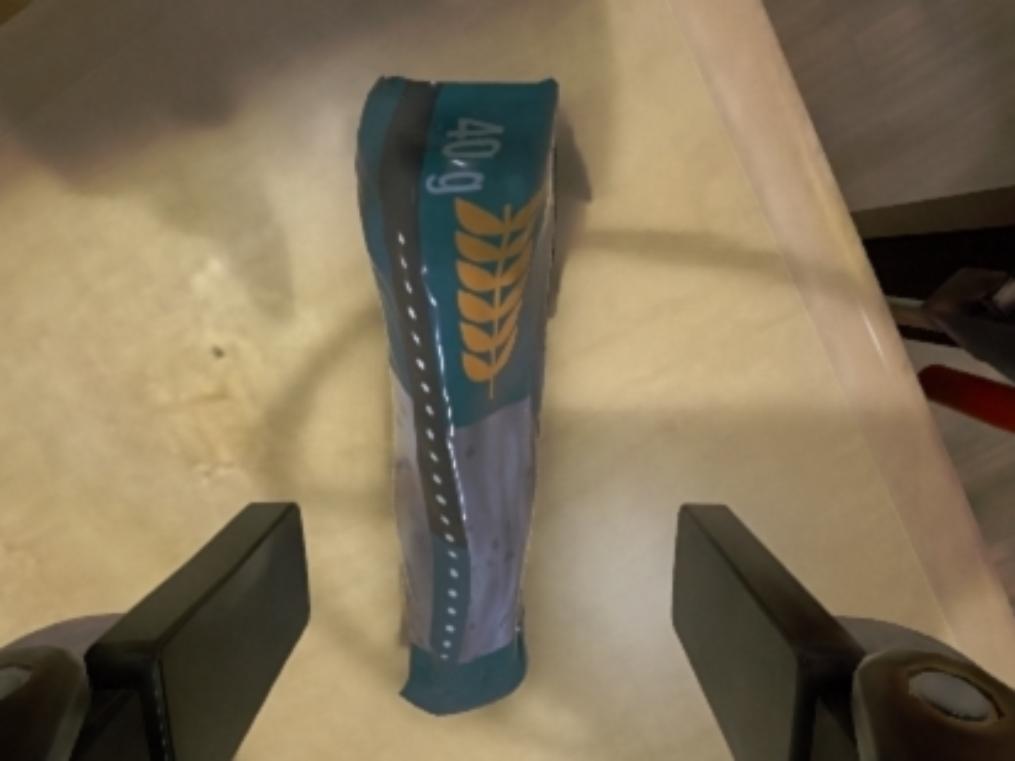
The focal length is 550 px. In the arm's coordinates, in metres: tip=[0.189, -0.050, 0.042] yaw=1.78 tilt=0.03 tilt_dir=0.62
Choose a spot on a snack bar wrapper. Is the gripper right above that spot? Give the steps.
Snack bar wrapper: pixel (469, 343)
Spot straight below the gripper: (490, 475)
Offset right in the picture: about -0.005 m
Offset up in the picture: about 0.032 m
Picture right, in the arm's axes = (cos(yaw), sin(yaw)) = (cos(1.78), sin(1.78)) = (-0.208, 0.978)
Picture up, in the arm's axes = (-sin(yaw), cos(yaw)) = (-0.978, -0.208)
Move = offset right * picture right + offset up * picture up = -0.005 * (-0.208, 0.978) + 0.032 * (-0.978, -0.208) = (-0.030, -0.012) m
Target = tip + move = (0.189, -0.050) + (-0.030, -0.012) = (0.159, -0.062) m
Length of the move = sqrt((-0.030)^2 + (-0.012)^2) = 0.032 m
Lined up (within 0.02 m)? 0.032 >= 0.02, so no
